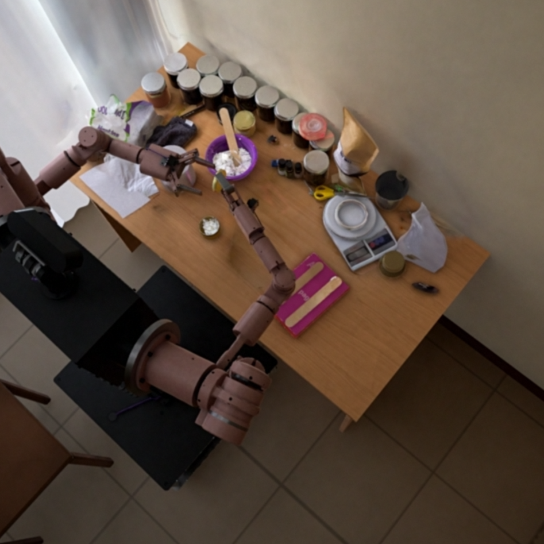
The translucent plastic bag at <424, 246> is how far from the camera?
a: 1.19 meters
b: 3.51 meters
c: 2.45 meters
d: 1.70 meters

d

The white kitchen scale at <359, 250> is how far from the camera?
a: 0.88 meters
b: 1.77 meters
c: 0.22 meters
d: 0.44 meters

b

The point at <250, 146> is how far from the camera?
a: 2.76 meters
b: 1.86 meters
c: 6.05 meters
d: 4.08 meters

b

The white paper napkin at <111, 176> is how far from the camera?
a: 0.91 meters
b: 1.89 meters
c: 3.95 meters

b

The point at <347, 222> is how far from the camera?
a: 1.78 meters
b: 2.84 meters
c: 4.52 meters

a

The point at <157, 499> is how far from the camera?
a: 2.29 meters
b: 1.16 meters

a

Let me check the distance from the white kitchen scale at <359, 250> to the translucent plastic bag at <424, 246>.
a: 0.18 meters
b: 0.33 meters

a

